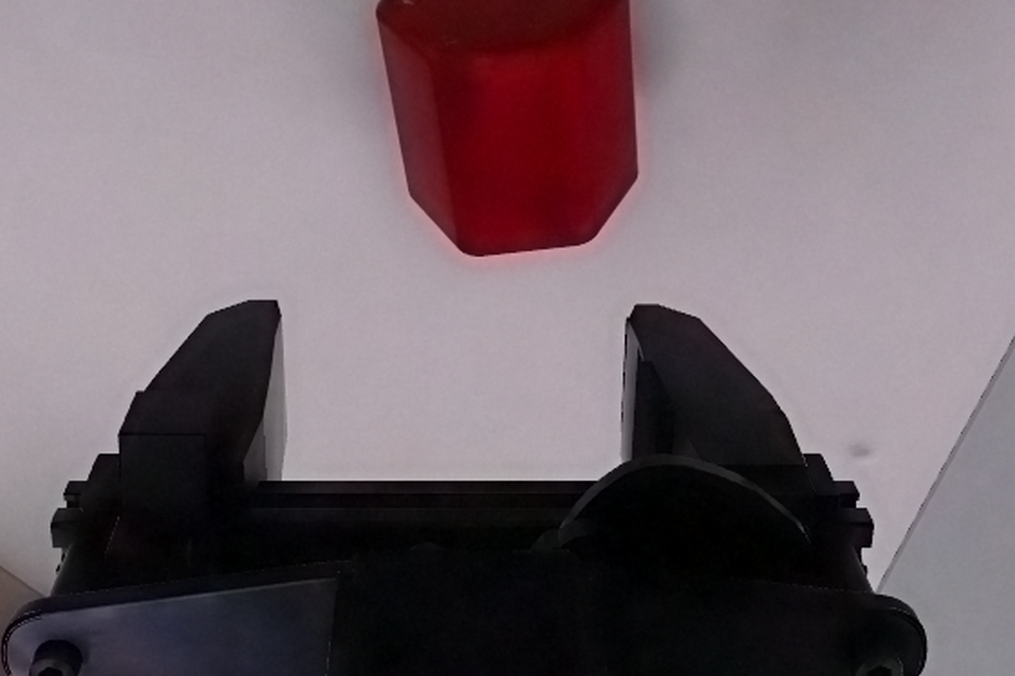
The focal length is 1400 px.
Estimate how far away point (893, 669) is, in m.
0.154
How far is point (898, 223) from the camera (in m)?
0.290
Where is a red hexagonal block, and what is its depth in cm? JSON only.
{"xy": [510, 71], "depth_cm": 22.0}
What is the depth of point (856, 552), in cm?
17.7
